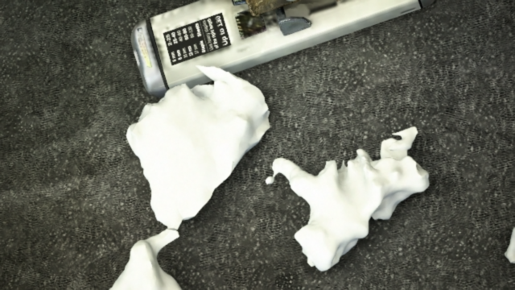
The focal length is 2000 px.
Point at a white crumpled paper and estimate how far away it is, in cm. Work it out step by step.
Location: (185, 159)
Endpoints: (149, 184), (241, 78)
Size in the image = sqrt((241 - 149)^2 + (184 - 78)^2) = 140 px
Actual size: about 14.3 cm
Distance from the camera = focal length * actual size / size in the image = 2000 * 14.3 / 140 = 204.3 cm
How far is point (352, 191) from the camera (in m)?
1.88
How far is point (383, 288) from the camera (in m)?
1.90
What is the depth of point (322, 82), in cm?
199.1
